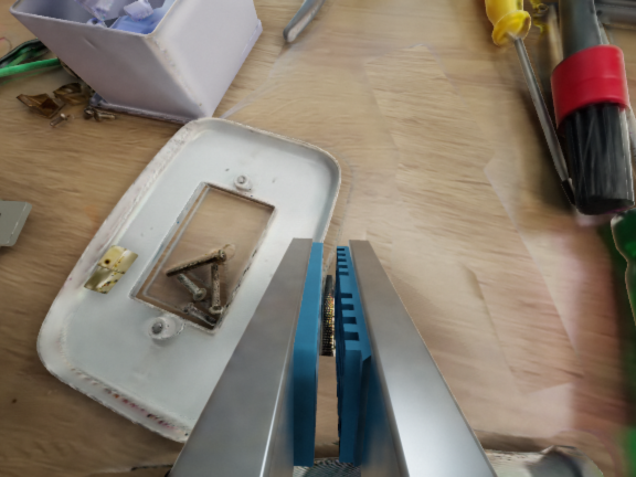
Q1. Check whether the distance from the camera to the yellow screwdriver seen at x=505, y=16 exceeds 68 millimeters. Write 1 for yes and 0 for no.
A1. 1

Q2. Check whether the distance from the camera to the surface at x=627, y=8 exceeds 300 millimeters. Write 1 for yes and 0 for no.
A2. 0

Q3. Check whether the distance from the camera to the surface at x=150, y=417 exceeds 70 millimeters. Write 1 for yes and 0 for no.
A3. 1

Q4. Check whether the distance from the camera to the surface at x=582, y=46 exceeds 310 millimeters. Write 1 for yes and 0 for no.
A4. 0

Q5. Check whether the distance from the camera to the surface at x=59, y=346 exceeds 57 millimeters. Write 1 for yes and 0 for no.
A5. 1

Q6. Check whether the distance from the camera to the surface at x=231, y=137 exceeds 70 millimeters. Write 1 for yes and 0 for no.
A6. 1

